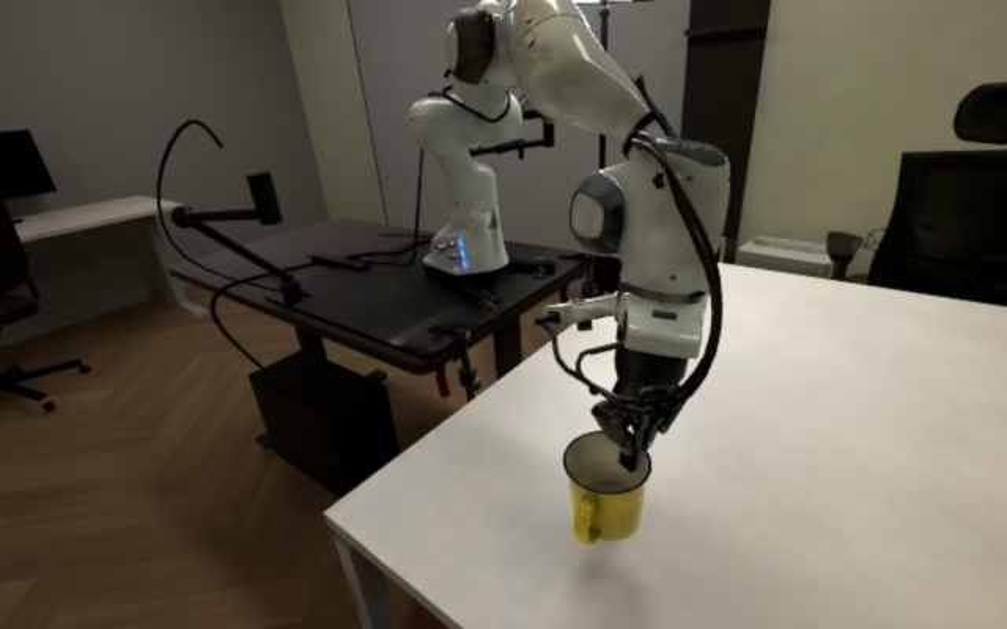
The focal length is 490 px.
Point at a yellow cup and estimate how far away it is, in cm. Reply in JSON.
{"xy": [604, 480], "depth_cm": 61.1}
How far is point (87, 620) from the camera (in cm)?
134.0
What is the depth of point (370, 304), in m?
1.152
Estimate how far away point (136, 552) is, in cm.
153.4
